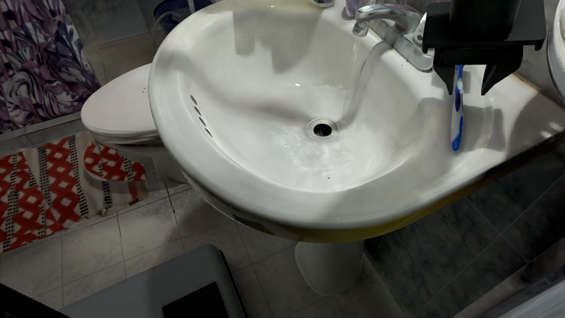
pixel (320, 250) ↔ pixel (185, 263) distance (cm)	38.7
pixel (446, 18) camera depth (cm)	34.1
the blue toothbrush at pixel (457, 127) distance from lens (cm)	38.7
